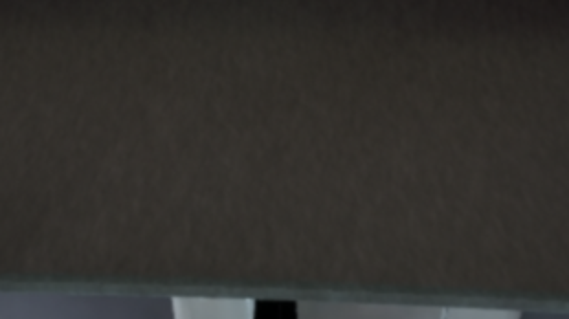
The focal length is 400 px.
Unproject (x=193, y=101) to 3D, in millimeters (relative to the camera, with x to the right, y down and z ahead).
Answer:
(-19, -12, 84)

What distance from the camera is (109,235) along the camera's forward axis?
2.73 inches

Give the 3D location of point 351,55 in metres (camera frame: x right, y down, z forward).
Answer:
(0.015, -0.023, 0.090)

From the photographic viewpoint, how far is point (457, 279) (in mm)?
67

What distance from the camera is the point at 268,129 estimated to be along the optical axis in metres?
0.082

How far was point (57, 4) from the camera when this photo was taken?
0.304 feet

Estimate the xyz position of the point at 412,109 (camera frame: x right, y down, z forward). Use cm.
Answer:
(2.7, -1.0, 8.5)

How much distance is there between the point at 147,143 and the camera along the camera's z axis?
80 mm

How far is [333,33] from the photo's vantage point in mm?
91

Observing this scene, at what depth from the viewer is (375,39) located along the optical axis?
0.299 feet

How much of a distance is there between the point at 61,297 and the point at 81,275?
9.4 cm

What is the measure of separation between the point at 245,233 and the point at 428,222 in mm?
34

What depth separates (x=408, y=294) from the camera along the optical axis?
0.064m

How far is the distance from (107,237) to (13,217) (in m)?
0.018

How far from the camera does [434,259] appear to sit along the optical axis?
69mm
